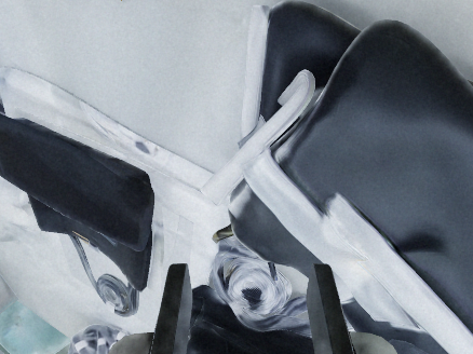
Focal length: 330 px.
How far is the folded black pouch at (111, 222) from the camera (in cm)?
56.8
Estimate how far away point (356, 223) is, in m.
0.287
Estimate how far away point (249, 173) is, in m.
0.276
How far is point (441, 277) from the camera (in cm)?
27.9
